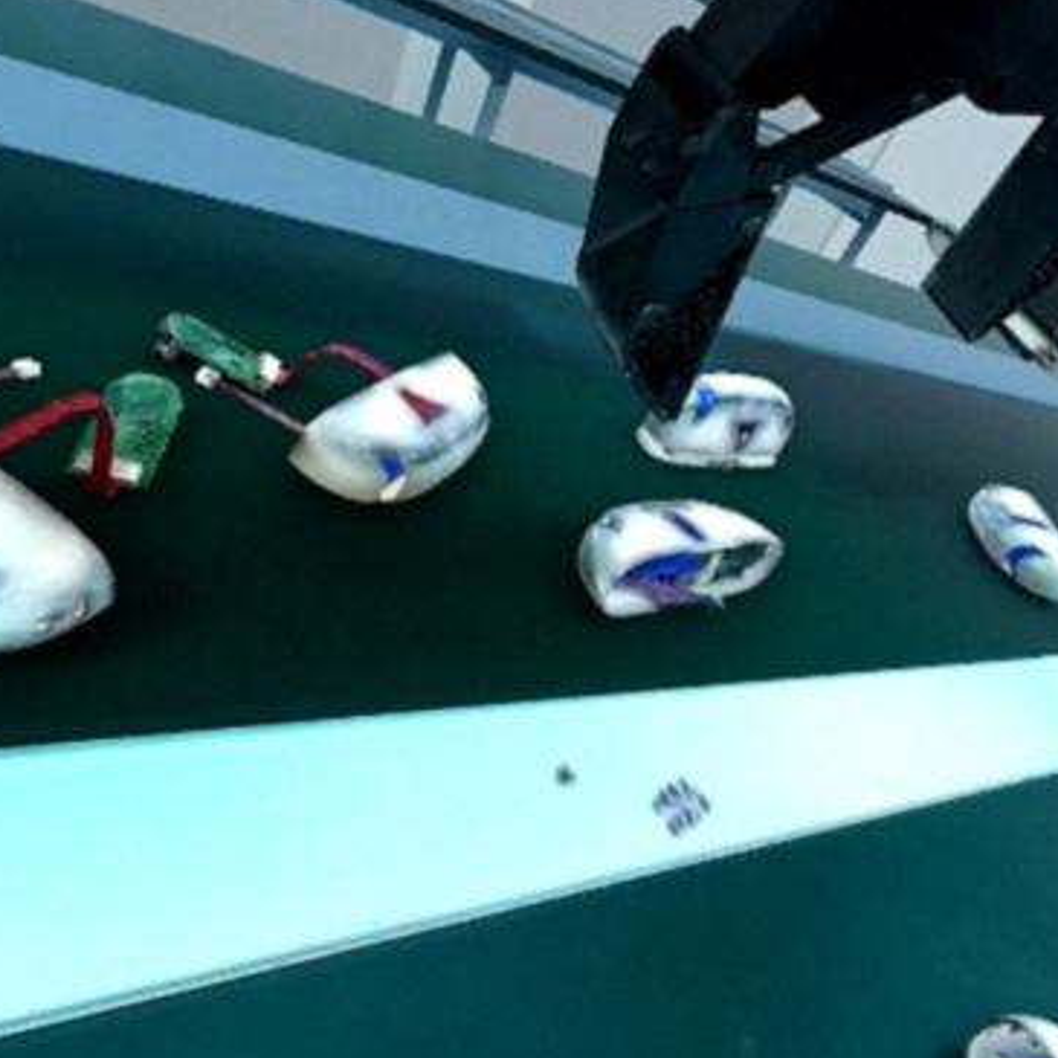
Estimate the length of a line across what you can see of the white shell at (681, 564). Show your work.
Real span ≈ 4.1 cm
Opposite edges: (677, 501), (684, 605)
Apparent span = √((684 - 677)² + (605 - 501)²) = 104 px
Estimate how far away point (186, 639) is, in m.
0.195
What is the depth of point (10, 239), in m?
0.303
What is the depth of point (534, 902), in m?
0.181
